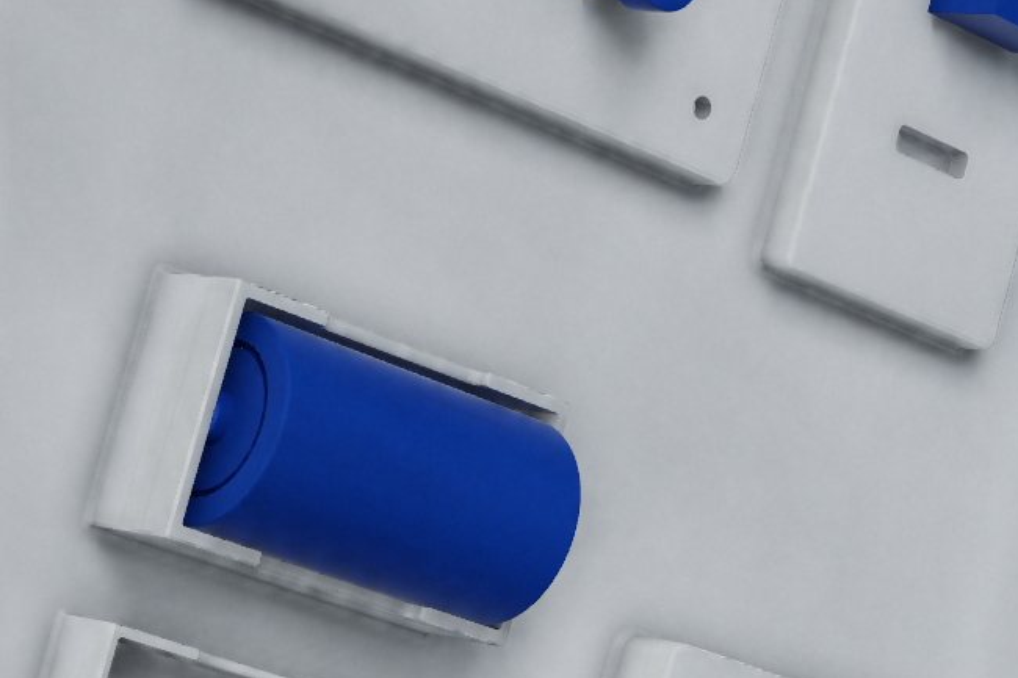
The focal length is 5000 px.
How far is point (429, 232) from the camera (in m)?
0.77
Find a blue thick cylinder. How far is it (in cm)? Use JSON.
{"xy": [414, 506], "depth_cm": 73.2}
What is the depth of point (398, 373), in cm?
73.8
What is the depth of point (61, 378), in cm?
72.6
